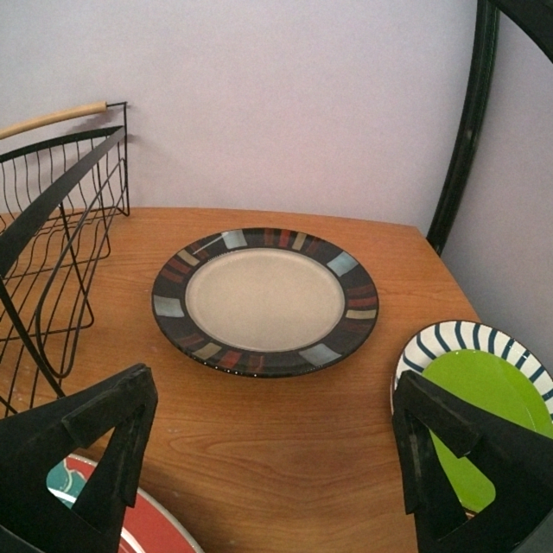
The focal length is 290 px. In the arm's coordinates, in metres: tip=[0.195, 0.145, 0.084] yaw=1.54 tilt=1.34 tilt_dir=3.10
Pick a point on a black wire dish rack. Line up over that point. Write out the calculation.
Black wire dish rack: pixel (9, 238)
Spot straight below the gripper: (265, 466)
Offset right in the picture ≈ -0.120 m
Offset up in the picture ≈ 0.024 m
Picture right, in the arm's axes = (cos(yaw), sin(yaw)) = (cos(1.54), sin(1.54)) = (0.031, 1.000)
Picture up, in the arm's axes = (-sin(yaw), cos(yaw)) = (-1.000, 0.031)
Move = offset right * picture right + offset up * picture up = -0.120 * (0.031, 1.000) + 0.024 * (-1.000, 0.031) = (-0.028, -0.119) m
Target = tip + move = (0.195, 0.145) + (-0.028, -0.119) = (0.167, 0.026) m
Length of the move = sqrt((-0.028)^2 + (-0.119)^2) = 0.122 m
Already lined up (within 0.02 m)? 0.122 >= 0.02, so no
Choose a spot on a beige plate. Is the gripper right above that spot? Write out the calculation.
Beige plate: pixel (205, 307)
Spot straight below the gripper: (265, 466)
Offset right in the picture ≈ -0.063 m
Offset up in the picture ≈ 0.144 m
Picture right, in the arm's axes = (cos(yaw), sin(yaw)) = (cos(1.54), sin(1.54)) = (0.031, 1.000)
Picture up, in the arm's axes = (-sin(yaw), cos(yaw)) = (-1.000, 0.031)
Move = offset right * picture right + offset up * picture up = -0.063 * (0.031, 1.000) + 0.144 * (-1.000, 0.031) = (-0.146, -0.059) m
Target = tip + move = (0.195, 0.145) + (-0.146, -0.059) = (0.049, 0.086) m
Length of the move = sqrt((-0.146)^2 + (-0.059)^2) = 0.157 m
Lined up (within 0.02 m)? 0.157 >= 0.02, so no
